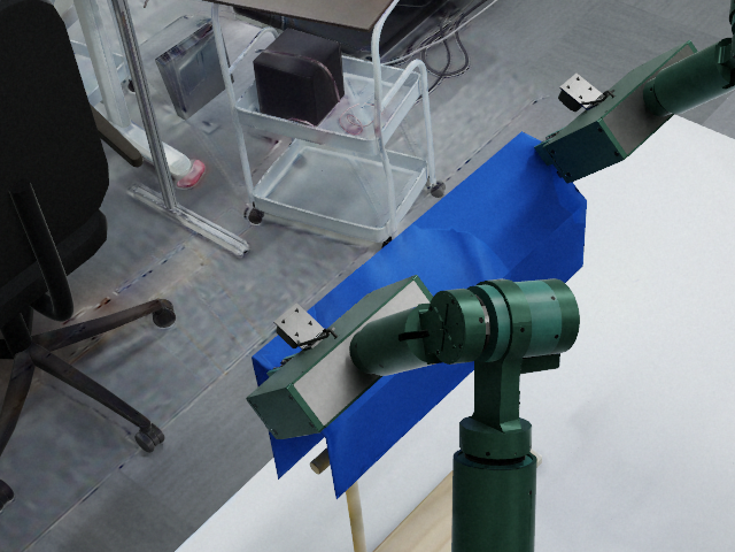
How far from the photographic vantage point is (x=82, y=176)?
89.47 inches

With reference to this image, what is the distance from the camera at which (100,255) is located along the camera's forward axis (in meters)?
3.08

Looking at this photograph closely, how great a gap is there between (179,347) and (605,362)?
1319 millimetres

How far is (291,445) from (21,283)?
126.3 centimetres

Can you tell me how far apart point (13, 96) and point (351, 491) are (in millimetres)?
1057

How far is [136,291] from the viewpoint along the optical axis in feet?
9.80

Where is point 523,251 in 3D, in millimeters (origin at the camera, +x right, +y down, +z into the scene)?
(159, -25, 1276)

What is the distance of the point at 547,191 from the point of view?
1309 mm

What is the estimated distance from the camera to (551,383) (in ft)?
5.79

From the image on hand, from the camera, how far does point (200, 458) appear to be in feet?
8.65

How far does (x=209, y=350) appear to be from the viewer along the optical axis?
9.321ft

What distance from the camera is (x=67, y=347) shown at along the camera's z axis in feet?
9.45

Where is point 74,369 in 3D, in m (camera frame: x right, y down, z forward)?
(-0.636, 0.203, 2.690)

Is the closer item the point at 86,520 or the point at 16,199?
the point at 16,199

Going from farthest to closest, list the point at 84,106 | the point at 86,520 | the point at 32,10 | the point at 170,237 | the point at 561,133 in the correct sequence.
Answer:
1. the point at 170,237
2. the point at 86,520
3. the point at 84,106
4. the point at 32,10
5. the point at 561,133

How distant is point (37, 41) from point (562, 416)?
41.45 inches

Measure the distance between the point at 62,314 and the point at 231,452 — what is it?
0.50 metres

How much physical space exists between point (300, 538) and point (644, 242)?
72.0 cm

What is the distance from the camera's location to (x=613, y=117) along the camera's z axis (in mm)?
1130

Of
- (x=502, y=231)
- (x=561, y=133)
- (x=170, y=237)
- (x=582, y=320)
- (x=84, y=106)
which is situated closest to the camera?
(x=561, y=133)

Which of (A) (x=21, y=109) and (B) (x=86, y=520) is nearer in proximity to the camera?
(A) (x=21, y=109)

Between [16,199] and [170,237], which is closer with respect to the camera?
[16,199]

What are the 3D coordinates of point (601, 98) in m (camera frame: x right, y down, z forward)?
(0.226, -0.172, 1.213)
